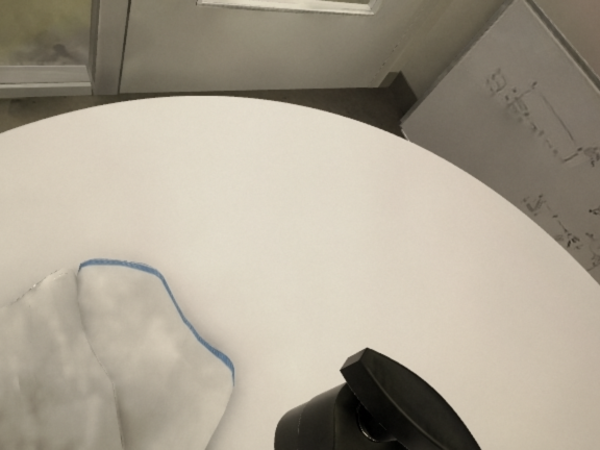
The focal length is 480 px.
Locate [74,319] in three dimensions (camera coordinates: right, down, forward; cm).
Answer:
(-13.7, 5.7, 28.9)

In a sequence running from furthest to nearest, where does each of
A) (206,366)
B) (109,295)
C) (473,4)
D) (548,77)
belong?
(473,4) → (548,77) → (206,366) → (109,295)

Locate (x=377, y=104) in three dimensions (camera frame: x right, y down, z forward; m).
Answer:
(0.283, -0.440, 1.777)

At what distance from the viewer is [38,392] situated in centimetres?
27.4

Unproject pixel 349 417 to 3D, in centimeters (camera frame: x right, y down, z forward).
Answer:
(1.3, 5.2, 13.1)

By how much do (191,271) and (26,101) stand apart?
1.08 metres

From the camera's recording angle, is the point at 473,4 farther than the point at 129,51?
Yes

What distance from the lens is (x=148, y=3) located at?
1127 millimetres

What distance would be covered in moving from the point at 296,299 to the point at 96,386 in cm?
18.8

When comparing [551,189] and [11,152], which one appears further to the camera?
[551,189]

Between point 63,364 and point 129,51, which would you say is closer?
point 63,364

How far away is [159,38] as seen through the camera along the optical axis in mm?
1228

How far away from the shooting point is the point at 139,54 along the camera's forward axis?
124.9 centimetres

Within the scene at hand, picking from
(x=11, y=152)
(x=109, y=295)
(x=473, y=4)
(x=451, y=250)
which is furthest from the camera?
(x=473, y=4)

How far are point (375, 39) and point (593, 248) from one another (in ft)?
2.92

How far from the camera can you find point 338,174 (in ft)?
1.70

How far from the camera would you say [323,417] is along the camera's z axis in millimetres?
135

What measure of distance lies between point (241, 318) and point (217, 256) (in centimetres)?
5.8

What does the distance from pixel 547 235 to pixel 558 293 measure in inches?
3.09

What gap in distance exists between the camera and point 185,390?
0.32 metres

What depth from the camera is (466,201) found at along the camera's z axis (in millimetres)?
579

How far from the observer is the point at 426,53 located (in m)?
1.69

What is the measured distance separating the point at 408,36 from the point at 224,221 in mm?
1417
